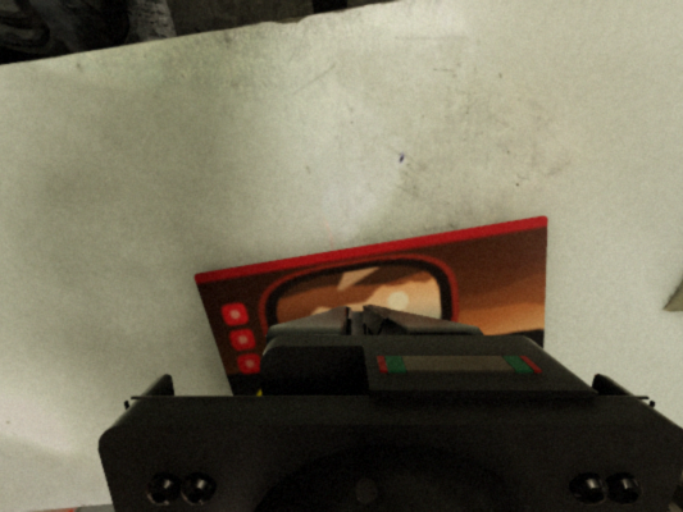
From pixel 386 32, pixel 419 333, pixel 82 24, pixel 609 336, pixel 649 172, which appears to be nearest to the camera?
pixel 419 333

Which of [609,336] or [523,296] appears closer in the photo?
[523,296]

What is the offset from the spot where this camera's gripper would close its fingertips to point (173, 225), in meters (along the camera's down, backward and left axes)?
(-0.057, -0.043, 0.130)

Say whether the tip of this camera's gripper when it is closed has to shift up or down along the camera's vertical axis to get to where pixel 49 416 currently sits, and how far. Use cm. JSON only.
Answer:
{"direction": "down", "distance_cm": 10.7}

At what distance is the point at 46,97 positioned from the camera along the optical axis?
170 millimetres

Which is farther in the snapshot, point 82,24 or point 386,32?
point 82,24

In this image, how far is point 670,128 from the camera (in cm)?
17.8

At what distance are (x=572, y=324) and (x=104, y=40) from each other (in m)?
1.215

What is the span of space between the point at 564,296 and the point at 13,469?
51.6 cm

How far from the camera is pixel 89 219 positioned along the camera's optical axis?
0.624ft

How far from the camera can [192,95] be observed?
0.170 meters

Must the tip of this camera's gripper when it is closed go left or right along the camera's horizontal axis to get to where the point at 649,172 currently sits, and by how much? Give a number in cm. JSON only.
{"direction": "right", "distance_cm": 20.4}

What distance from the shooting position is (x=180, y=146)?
0.584ft

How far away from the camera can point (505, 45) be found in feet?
0.541

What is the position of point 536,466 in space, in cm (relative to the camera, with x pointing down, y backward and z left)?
(3.7, -4.7, -3.4)

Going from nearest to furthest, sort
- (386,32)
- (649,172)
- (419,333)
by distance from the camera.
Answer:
(419,333)
(386,32)
(649,172)

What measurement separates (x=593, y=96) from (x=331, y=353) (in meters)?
0.235

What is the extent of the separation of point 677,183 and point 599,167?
59 mm

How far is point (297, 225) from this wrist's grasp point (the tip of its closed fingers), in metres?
0.082

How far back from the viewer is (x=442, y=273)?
0.602 ft

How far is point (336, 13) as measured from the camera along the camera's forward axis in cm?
16.0

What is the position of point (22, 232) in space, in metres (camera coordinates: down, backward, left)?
(-0.017, -0.192, 0.232)

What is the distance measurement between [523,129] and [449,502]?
0.694ft

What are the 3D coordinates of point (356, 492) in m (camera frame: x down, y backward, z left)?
(0.034, -0.039, -0.002)

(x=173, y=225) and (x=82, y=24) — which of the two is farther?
(x=82, y=24)

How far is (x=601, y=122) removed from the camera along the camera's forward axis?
0.580ft

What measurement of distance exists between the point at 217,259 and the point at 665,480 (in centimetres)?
21.6
